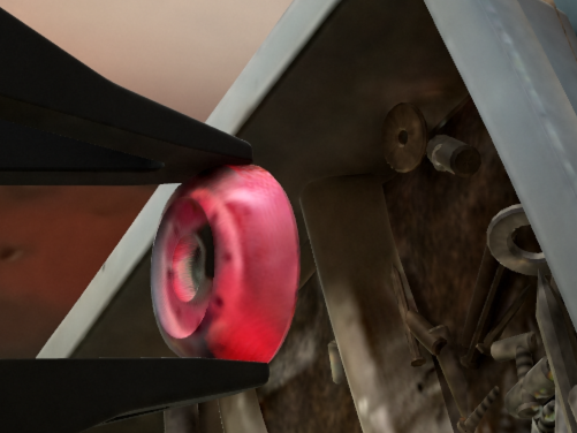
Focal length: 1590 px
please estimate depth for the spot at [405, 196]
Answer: approx. 0.325 m
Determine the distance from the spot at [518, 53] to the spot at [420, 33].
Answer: approx. 0.048 m
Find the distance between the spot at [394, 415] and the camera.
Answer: approx. 0.310 m
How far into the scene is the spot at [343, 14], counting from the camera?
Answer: approx. 0.291 m
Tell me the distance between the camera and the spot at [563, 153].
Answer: approx. 0.242 m
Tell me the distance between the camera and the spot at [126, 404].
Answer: approx. 0.240 m
